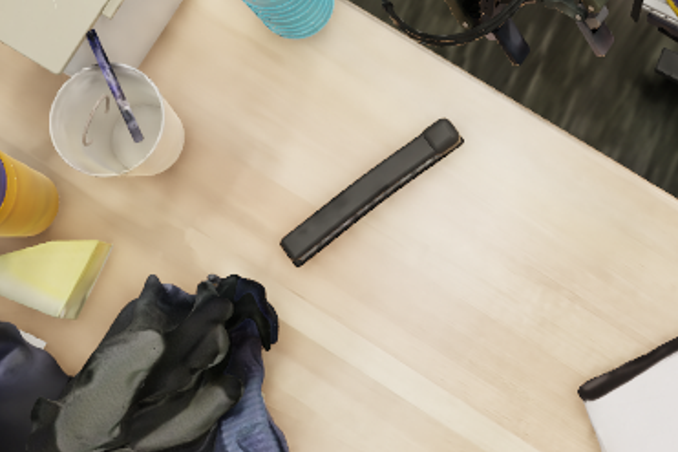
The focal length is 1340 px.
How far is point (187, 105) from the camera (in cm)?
130.1
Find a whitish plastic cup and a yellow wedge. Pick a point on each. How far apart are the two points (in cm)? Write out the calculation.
Whitish plastic cup: at (108, 116), depth ≈ 127.6 cm
Yellow wedge: at (17, 273), depth ≈ 122.9 cm
Offset in the image plane ≈ 15.9 cm
Depth offset = 127.6 - 122.9 = 4.7 cm
Total distance = √(offset in the image plane² + depth offset²) = √(15.9² + 4.7²) = 16.6 cm
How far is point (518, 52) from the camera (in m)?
1.120
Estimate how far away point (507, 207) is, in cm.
126.7
